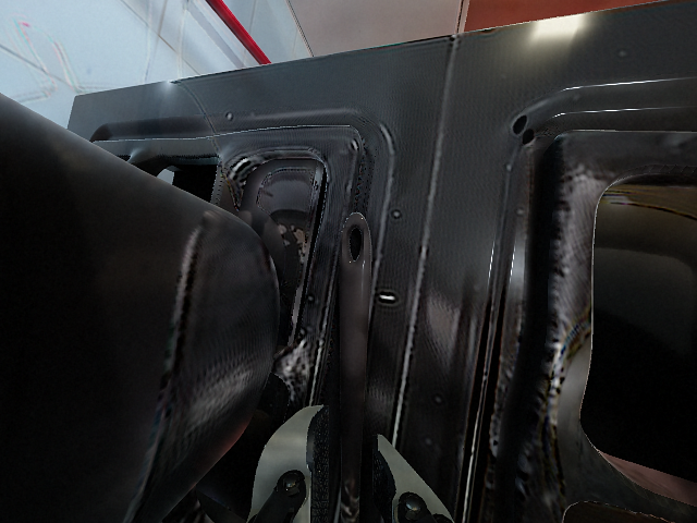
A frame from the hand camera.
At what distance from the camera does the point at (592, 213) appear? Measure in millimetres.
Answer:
100 mm
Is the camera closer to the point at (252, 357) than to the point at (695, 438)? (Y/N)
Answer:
Y
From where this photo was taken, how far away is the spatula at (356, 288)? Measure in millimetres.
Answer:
128 mm
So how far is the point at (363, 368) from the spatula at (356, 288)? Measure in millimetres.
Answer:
46 mm
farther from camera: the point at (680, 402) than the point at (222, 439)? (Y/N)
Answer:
Y
